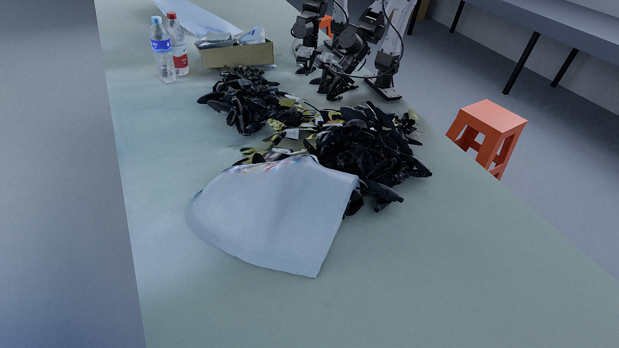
The clear water bottle located at (165,60) sits 119.2 centimetres from the camera.
Of the white plastic bag located at (239,204) and the brown cardboard box located at (222,59), nearest the camera position is the white plastic bag.
The spot at (243,92) sits 119.8 centimetres from the camera.
The z-distance from the camera to the spot at (495,118) is 183.3 centimetres.
The nearer to the camera, of the spot at (139,124) and the spot at (604,313), is the spot at (604,313).
Straight-line distance, the spot at (139,124) to the spot at (420,202): 86.8 centimetres.
Along the optical axis, the spot at (420,202) is offset behind the spot at (331,283) by 21.2 centimetres.
As far as I can tell, the spot at (464,327) is 65.7 centimetres from the camera.
